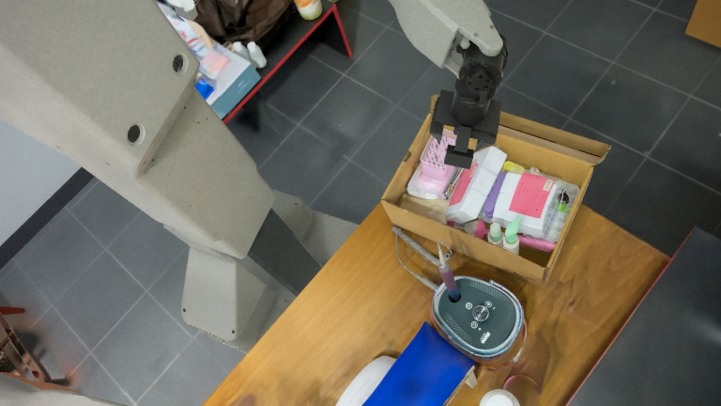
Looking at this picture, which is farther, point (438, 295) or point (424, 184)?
point (424, 184)

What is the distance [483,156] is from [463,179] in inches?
2.35

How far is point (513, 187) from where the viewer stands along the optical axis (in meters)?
1.065

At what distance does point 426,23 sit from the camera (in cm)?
80.9

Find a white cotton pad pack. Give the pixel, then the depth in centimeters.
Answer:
(537, 199), 104.3 centimeters

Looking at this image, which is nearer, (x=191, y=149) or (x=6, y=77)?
(x=6, y=77)

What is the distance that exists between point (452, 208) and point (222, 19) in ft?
4.511

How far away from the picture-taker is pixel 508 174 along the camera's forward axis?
1.080 meters

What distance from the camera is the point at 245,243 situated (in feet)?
3.889

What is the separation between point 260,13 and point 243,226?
1.204m

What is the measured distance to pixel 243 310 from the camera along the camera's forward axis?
1.614 metres

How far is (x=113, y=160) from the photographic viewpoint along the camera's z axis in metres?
0.794

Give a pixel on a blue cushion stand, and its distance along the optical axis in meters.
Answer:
(422, 362), 0.885 meters

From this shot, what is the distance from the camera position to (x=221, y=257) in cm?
158.6

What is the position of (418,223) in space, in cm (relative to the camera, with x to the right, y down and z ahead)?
(11.2, 3.9, 108.1)

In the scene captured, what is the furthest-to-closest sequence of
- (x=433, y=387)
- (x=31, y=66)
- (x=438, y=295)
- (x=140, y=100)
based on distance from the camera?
1. (x=438, y=295)
2. (x=433, y=387)
3. (x=140, y=100)
4. (x=31, y=66)

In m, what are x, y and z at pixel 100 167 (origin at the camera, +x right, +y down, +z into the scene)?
(-0.407, -0.055, 0.878)

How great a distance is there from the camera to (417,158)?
3.771 ft

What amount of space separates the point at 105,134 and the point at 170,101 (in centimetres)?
11.5
